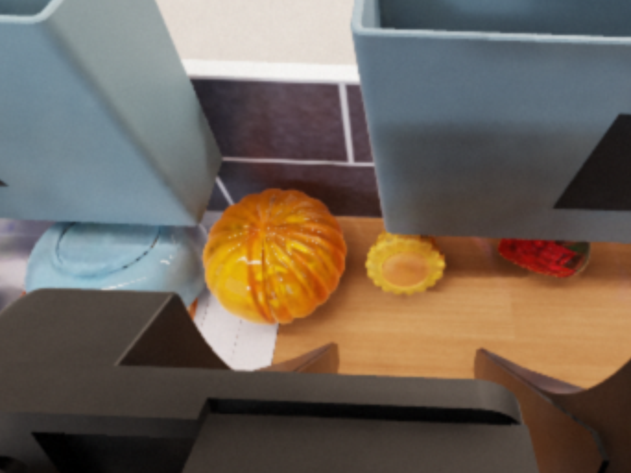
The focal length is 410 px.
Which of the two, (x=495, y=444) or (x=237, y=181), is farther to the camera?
(x=237, y=181)

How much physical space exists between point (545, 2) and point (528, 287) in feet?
0.465

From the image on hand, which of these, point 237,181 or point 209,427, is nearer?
point 209,427

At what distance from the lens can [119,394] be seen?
4.4 cm

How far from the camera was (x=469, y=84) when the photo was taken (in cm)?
8.8

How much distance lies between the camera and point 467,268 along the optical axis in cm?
21.1

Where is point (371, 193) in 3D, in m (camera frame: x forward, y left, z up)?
(0.212, -0.031, 0.024)

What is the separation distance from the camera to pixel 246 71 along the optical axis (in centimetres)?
15.8

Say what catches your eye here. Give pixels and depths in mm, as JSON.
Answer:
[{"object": "orange pumpkin", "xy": [294, 246], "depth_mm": 182}, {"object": "yellow squash", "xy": [423, 259], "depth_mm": 193}]

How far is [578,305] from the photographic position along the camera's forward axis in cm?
19.2

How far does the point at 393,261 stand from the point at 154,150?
11.0cm

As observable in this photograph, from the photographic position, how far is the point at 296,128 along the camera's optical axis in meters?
0.177

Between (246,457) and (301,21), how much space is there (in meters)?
1.326

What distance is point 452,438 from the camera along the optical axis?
36 millimetres

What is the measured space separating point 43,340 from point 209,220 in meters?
0.202

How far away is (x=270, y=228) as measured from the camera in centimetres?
18.6

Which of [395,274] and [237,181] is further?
[237,181]

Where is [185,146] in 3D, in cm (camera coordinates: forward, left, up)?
(16.3, 4.5, 3.5)
